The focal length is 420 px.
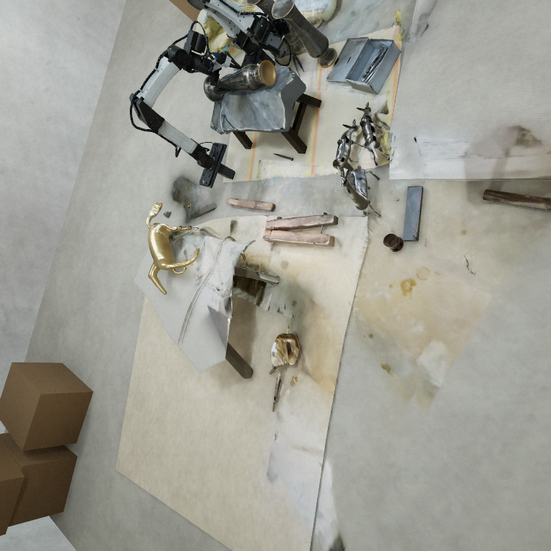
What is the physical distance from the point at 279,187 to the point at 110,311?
1306 mm

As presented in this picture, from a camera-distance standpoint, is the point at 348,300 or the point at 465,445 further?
the point at 348,300

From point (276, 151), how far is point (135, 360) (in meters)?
1.310

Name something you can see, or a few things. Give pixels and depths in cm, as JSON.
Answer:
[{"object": "dark metal vase", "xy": [250, 72], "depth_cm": 156.8}, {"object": "black metal deer figurine", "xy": [339, 163], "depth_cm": 150.9}, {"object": "blue-grey low stool", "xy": [274, 109], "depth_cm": 158.9}, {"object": "dark brown wooden stick", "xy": [509, 196], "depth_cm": 128.1}]

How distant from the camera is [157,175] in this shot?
2.430 meters

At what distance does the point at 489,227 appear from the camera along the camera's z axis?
132.4 centimetres

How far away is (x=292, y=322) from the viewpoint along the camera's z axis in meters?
1.692

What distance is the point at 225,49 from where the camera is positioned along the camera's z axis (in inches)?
84.23

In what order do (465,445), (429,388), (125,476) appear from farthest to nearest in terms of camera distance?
(125,476) → (429,388) → (465,445)

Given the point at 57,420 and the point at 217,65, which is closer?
the point at 217,65

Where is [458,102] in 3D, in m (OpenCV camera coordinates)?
(0.631, -0.597, 1.447)

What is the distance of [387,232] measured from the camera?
1525mm

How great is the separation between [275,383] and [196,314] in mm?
421

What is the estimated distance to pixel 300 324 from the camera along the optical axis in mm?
1668

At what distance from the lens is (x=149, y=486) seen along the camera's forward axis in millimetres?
2008

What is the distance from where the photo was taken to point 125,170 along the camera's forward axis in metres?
2.639

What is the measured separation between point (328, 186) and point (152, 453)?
1.505 metres

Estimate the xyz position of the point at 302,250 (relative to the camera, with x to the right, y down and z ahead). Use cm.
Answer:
(11.1, -10.5, 172.6)
